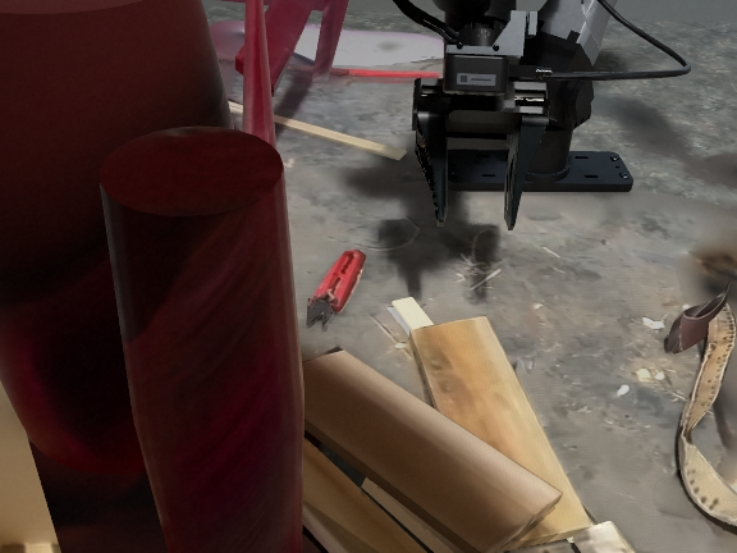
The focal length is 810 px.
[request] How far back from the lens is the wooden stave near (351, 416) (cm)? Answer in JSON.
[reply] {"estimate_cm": 55.5}
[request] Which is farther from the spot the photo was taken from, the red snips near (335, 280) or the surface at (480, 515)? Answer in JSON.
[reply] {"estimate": "red snips near (335, 280)"}
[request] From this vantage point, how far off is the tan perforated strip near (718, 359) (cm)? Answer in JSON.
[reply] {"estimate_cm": 61.8}
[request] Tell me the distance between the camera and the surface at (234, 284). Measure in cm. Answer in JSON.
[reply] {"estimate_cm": 32.9}
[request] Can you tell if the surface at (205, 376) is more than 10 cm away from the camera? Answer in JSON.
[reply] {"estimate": true}
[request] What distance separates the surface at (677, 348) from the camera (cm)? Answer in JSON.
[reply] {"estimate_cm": 64.7}
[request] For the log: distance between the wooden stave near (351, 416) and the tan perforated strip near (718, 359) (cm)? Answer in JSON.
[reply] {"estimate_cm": 29.2}
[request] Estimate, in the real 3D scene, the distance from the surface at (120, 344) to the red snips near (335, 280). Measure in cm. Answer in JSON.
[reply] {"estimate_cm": 25.7}
